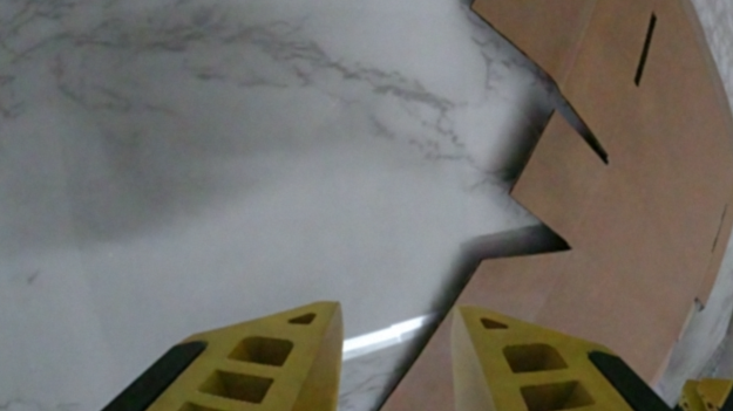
how much do i slide the jaws over and up or down so they're lined up on pixel (204, 327) Left 65 millimetres, down 25 millimetres.
Hey, is the unfolded brown cardboard box at pixel (660, 205) within 520 millimetres of your fingertips right now? Yes.
How far ahead along the tool axis is pixel (204, 327) from the TCP? About 8 millimetres.
